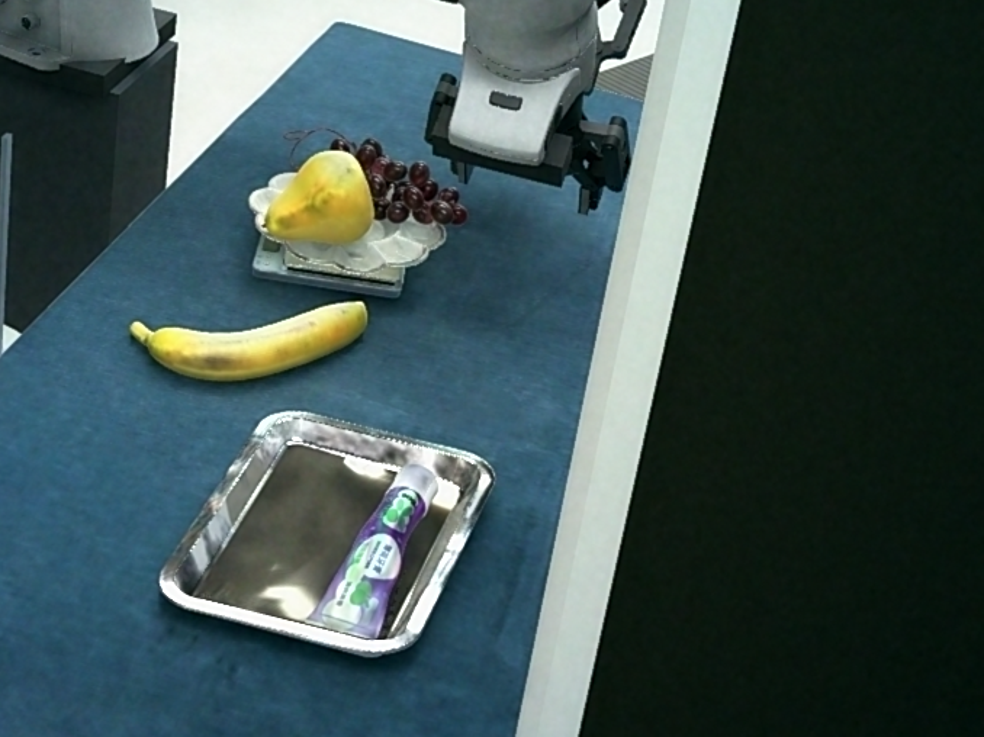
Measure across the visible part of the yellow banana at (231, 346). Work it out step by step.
Physical size ≈ 16.8 cm
Endpoints: (151, 354), (358, 335)
Size in pixels = √((358 − 151)² + (354 − 335)²) = 208 px
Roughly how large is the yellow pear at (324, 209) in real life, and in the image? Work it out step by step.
Physical size ≈ 7.8 cm
Endpoints: (299, 240), (361, 167)
Size in pixels = √((361 − 299)² + (240 − 167)²) = 96 px
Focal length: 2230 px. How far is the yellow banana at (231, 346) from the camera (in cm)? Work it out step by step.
Depth = focal length × physical size / size in pixels = 2230 × 16.8 / 208 = 180.1 cm
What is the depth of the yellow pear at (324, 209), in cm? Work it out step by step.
Depth = focal length × physical size / size in pixels = 2230 × 7.8 / 96 = 181.2 cm
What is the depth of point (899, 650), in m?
1.124
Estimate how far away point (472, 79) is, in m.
1.457
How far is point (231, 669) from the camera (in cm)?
142.0
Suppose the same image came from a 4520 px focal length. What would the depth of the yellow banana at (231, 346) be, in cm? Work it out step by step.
Depth = focal length × physical size / size in pixels = 4520 × 16.8 / 208 = 365.1 cm
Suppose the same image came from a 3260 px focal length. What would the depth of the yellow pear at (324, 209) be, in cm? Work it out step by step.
Depth = focal length × physical size / size in pixels = 3260 × 7.8 / 96 = 264.9 cm
